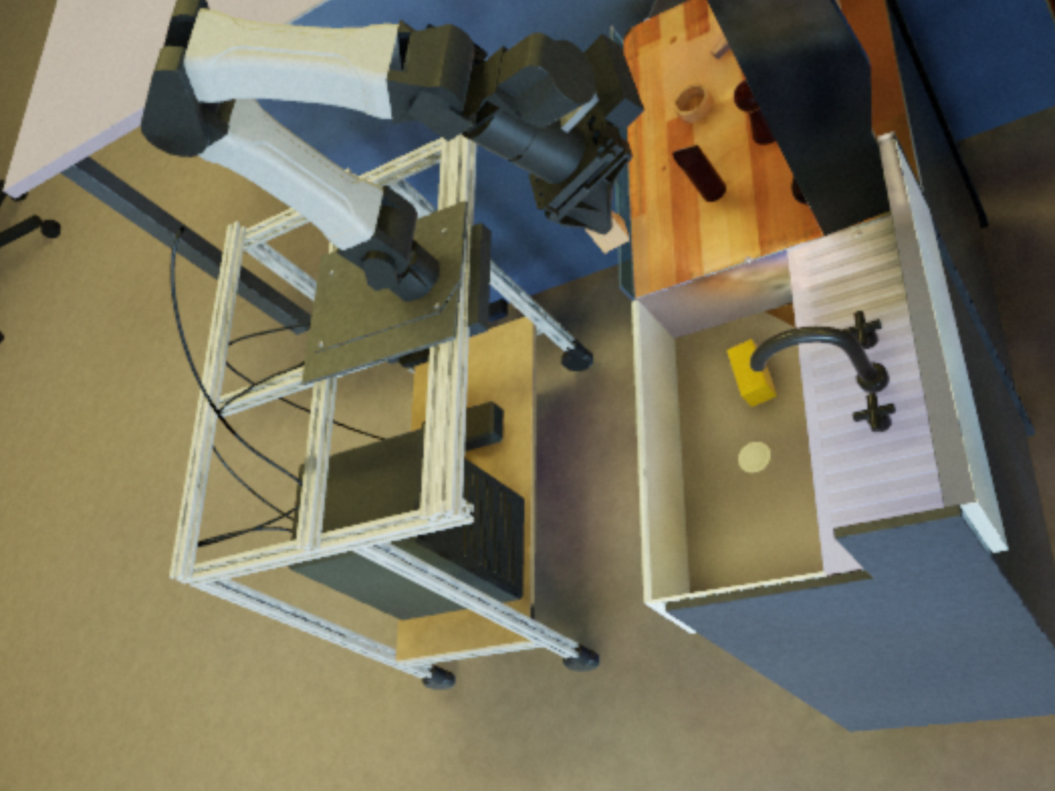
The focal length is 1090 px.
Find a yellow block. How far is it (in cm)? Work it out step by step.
Location: (763, 390)
Edges: (741, 343), (761, 403)
Apparent size = √((761 - 741)² + (403 - 343)²) = 63 px
Physical size ≈ 6.6 cm
Distance = focal length · physical size / apparent size = 1090 · 6.6 / 63 = 114.2 cm
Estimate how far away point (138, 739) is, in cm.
217.1
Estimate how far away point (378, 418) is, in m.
2.12
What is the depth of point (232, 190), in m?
2.79
